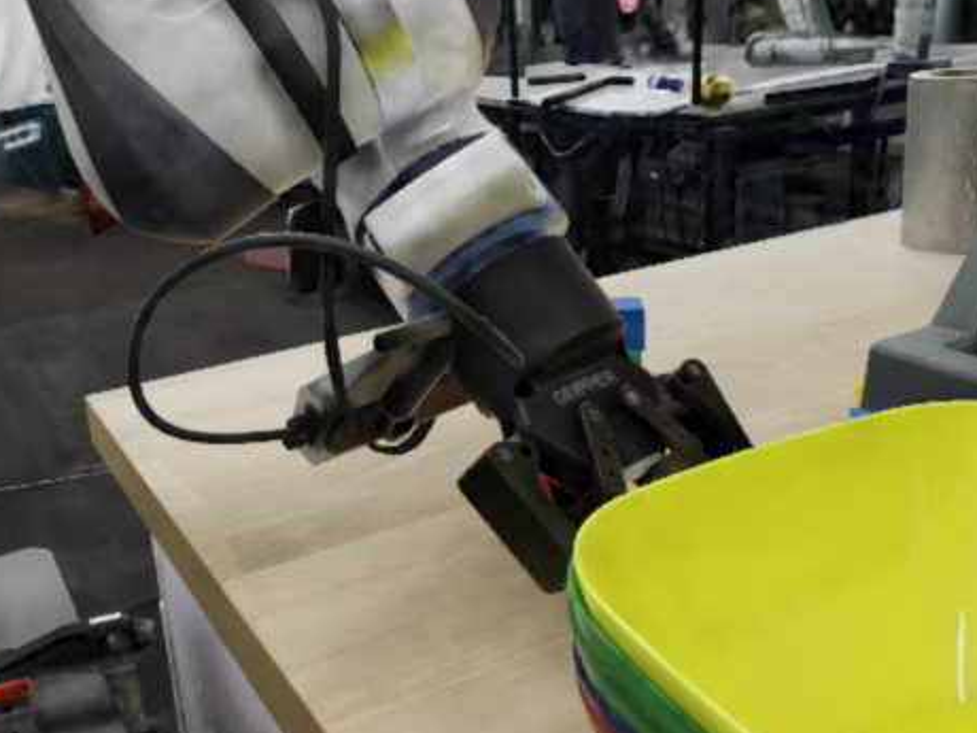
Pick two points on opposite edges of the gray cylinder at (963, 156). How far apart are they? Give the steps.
Real size ≈ 17.7 cm
Endpoints: (958, 254), (968, 68)
Size in the image = √((968 - 958)² + (254 - 68)²) = 186 px
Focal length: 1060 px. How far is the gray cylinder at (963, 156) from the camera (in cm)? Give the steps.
Depth = focal length × real size / size in the image = 1060 × 17.7 / 186 = 100.9 cm
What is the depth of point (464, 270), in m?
0.459
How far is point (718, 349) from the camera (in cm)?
78.3
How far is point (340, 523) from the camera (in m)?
0.577
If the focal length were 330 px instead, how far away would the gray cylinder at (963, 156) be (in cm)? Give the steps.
Depth = focal length × real size / size in the image = 330 × 17.7 / 186 = 31.4 cm
